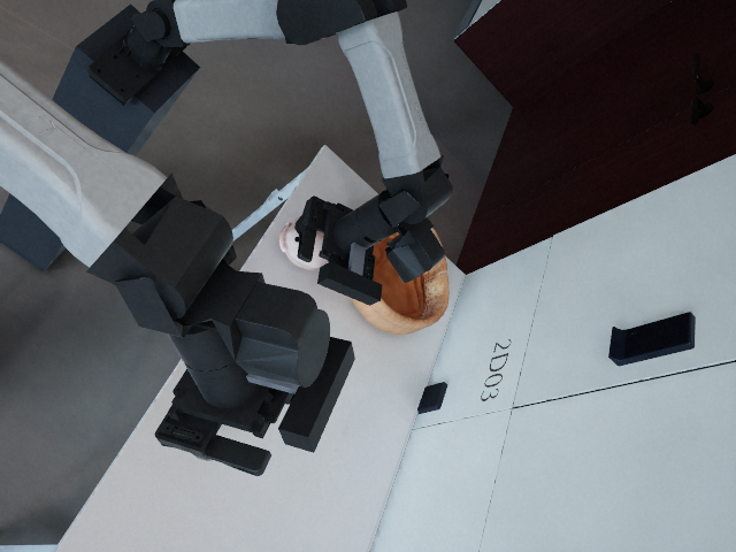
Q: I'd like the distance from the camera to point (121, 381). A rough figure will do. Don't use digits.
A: One hundred fifty-three centimetres.
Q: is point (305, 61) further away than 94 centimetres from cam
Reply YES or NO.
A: YES.
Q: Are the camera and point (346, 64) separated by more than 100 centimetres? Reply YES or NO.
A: YES.
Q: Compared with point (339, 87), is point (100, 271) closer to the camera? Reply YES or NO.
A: YES.
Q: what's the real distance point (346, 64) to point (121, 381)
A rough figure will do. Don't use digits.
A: One hundred fifty-five centimetres.
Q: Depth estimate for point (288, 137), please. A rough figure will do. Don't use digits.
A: Two hundred fifteen centimetres.
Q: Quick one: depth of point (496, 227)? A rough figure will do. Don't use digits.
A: Two hundred forty-three centimetres.
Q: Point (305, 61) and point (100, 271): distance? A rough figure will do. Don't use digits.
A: Two hundred nine centimetres.
